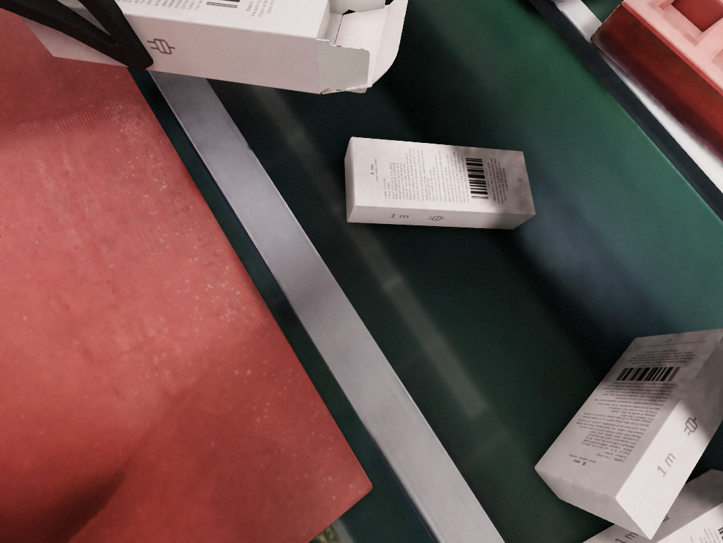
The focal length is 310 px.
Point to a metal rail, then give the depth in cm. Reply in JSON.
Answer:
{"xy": [311, 281], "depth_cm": 23.7}

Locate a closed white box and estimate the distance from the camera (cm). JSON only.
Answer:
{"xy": [638, 437], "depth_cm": 20.9}

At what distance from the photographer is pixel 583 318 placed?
0.29 m

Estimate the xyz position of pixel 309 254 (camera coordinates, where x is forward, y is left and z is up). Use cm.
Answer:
(24.4, 4.3, 1.2)

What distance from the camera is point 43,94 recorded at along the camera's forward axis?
233 mm

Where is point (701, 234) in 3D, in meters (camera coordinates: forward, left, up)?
(0.361, -0.346, 0.034)

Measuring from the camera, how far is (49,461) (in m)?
0.16

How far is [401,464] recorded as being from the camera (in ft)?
0.69

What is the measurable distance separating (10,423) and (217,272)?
0.488 ft

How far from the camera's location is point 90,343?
0.19 m

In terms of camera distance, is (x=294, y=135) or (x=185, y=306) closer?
(x=185, y=306)

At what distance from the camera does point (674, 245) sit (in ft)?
1.14

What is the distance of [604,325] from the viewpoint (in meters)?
0.30

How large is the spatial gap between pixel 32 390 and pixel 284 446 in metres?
0.16

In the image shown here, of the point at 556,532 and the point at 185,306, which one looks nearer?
the point at 185,306

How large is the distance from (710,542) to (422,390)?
21.3cm

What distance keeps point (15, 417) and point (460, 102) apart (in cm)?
43.9

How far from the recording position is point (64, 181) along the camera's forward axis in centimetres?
21.6

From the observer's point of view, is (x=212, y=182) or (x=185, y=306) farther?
(x=212, y=182)
